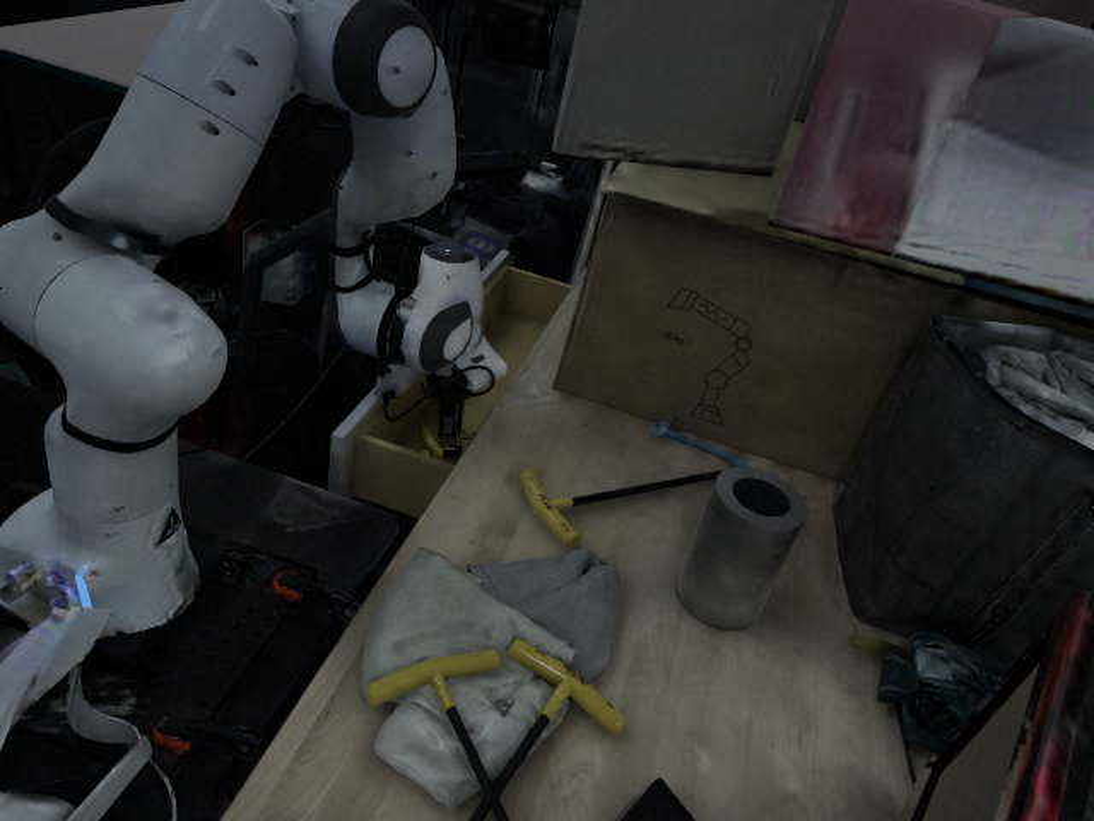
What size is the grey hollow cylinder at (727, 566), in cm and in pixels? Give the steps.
True size ≈ 18.1 cm
Edges: (701, 622), (772, 475)
Apparent size = √((772 − 701)² + (622 − 475)²) = 163 px
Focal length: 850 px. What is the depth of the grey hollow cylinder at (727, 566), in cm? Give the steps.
Distance from the camera = focal length × true size ÷ apparent size = 850 × 18.1 ÷ 163 = 94.4 cm
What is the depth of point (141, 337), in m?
0.650
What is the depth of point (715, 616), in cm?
93.1
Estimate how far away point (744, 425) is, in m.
1.223
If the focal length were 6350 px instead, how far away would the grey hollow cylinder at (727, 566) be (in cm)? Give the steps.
Distance from the camera = focal length × true size ÷ apparent size = 6350 × 18.1 ÷ 163 = 705.1 cm
